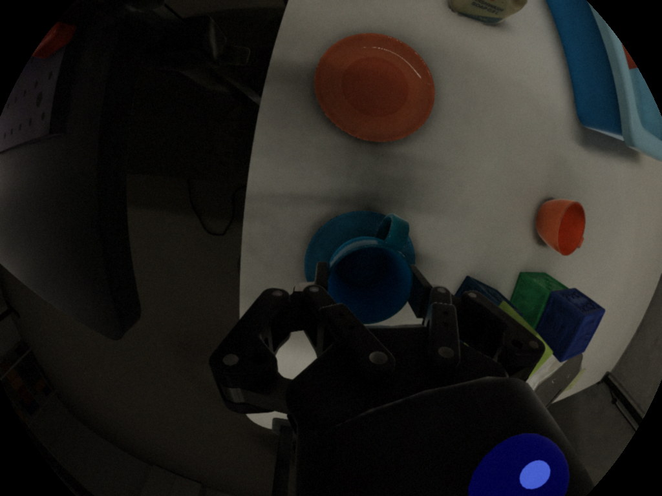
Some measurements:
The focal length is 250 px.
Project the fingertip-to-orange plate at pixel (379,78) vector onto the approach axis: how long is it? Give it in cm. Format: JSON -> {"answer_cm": 4.2}
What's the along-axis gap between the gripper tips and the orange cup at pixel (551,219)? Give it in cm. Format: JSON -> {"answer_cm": 1.3}
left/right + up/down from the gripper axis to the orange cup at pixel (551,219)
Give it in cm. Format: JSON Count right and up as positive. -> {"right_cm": 19.7, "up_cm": 4.3}
